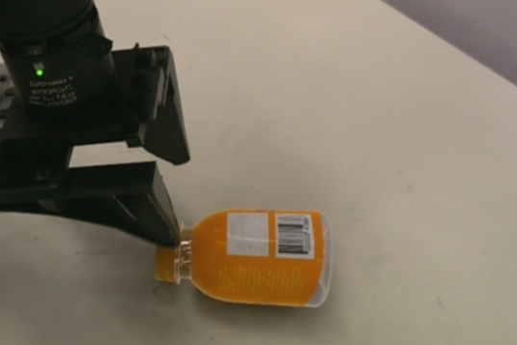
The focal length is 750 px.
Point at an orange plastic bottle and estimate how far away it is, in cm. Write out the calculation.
Pixel: (229, 266)
Endpoints: (168, 251), (331, 259)
Size in the image = √((331 − 168)² + (259 − 251)²) = 163 px
Physical size ≈ 10.9 cm
Distance = focal length × physical size / size in the image = 750 × 10.9 / 163 = 50.2 cm
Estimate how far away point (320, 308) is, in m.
0.539
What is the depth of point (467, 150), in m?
0.653
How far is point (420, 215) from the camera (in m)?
0.601
